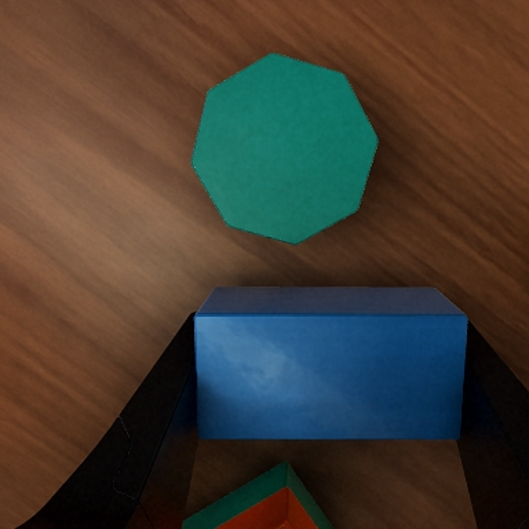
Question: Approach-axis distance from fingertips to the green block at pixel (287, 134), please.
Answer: Around 0.6 centimetres forward.

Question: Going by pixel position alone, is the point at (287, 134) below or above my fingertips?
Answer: In the camera image, the point at (287, 134) is above the fingertips.

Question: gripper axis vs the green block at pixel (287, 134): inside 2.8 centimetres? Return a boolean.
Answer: False

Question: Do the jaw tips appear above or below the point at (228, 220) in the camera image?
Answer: The jaw tips appear below the point at (228, 220) in the camera image.

